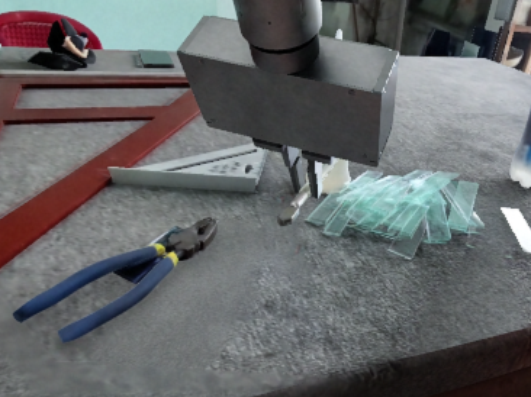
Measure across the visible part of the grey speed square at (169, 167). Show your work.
Actual size ~ 18.9 cm
Edge pixels: (107, 167), (262, 167)
Apparent size = 262 - 107 = 155 px
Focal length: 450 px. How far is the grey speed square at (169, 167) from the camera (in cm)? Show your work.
Distance = focal length * actual size / apparent size = 450 * 18.9 / 155 = 54.9 cm
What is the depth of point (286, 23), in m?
0.259
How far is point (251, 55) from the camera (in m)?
0.297
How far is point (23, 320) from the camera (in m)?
0.340
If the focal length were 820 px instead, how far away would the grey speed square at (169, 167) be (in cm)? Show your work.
Distance = focal length * actual size / apparent size = 820 * 18.9 / 155 = 100.0 cm
